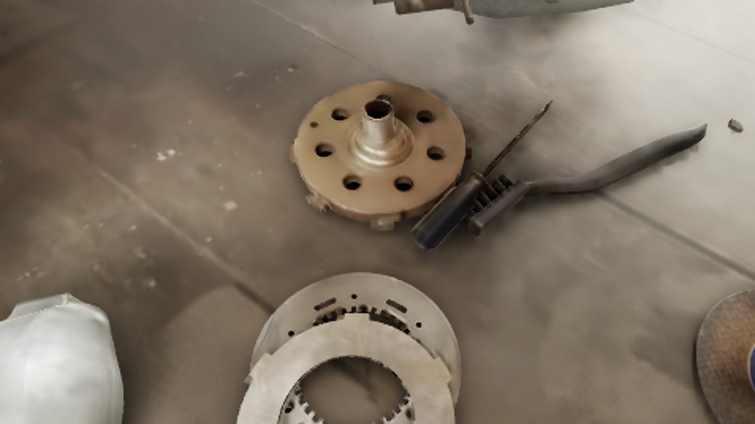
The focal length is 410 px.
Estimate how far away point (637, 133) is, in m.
0.272
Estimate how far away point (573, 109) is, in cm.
27.9
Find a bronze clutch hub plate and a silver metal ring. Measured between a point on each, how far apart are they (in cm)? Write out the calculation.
Bronze clutch hub plate: pixel (377, 111), depth ≈ 23.5 cm
Silver metal ring: pixel (284, 367), depth ≈ 19.1 cm
Difference across the image ≈ 14.1 cm
Depth difference = 23.5 − 19.1 = 4.4 cm
Straight-line distance = √(difference across the image² + depth difference²) = √(14.1² + 4.4²) = 14.8 cm
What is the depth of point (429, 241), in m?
0.215
